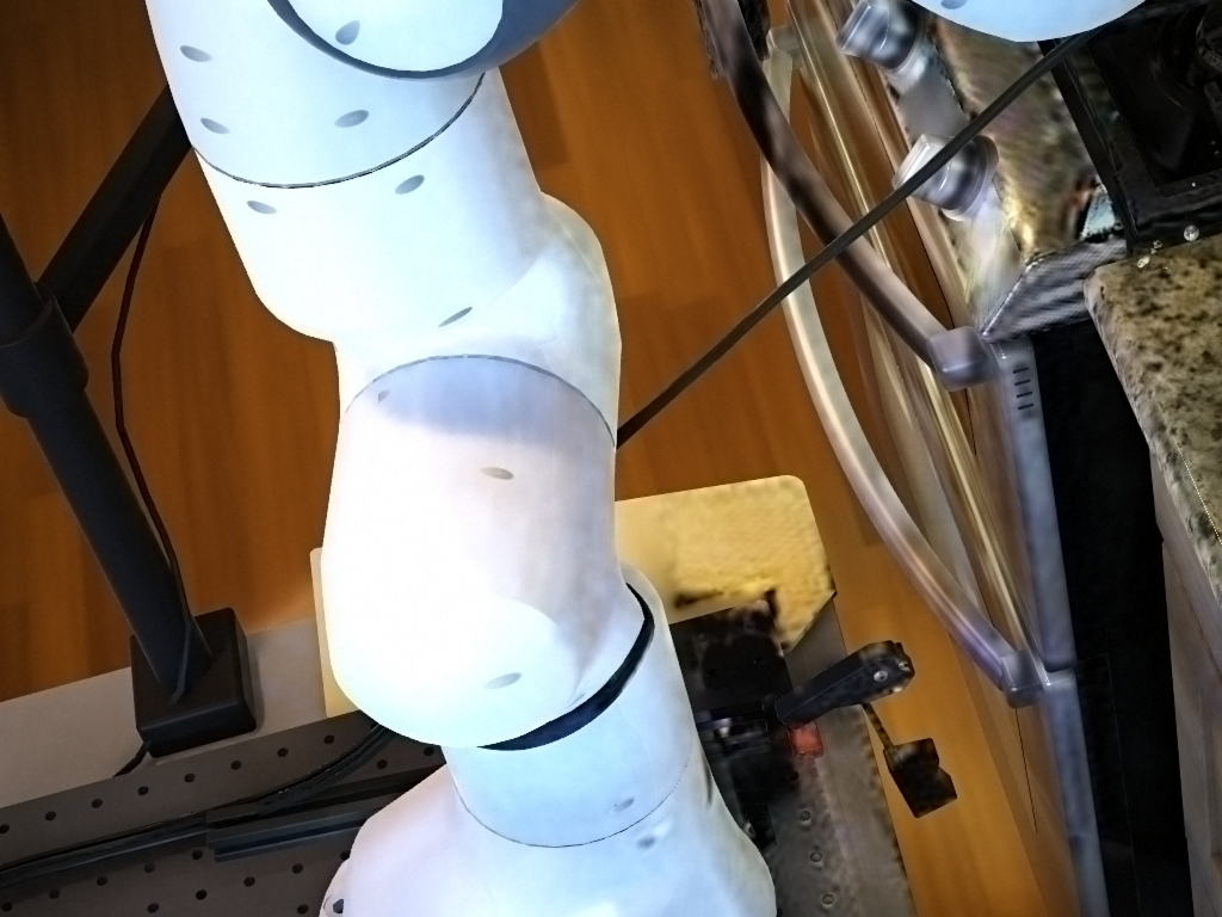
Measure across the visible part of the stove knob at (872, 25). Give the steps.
True span ~ 4.1 cm
Edge pixels: (849, 17), (914, 41)
Span in the image = sqrt((914 - 849)**2 + (41 - 17)**2) = 69 px
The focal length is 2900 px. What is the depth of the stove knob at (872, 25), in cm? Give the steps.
Depth = focal length * true span / span in the image = 2900 * 4.1 / 69 = 172.3 cm
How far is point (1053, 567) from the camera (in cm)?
174.9
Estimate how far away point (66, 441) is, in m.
1.408
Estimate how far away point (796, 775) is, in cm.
144.9
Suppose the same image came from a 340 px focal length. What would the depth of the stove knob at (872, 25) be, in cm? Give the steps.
Depth = focal length * true span / span in the image = 340 * 4.1 / 69 = 20.2 cm
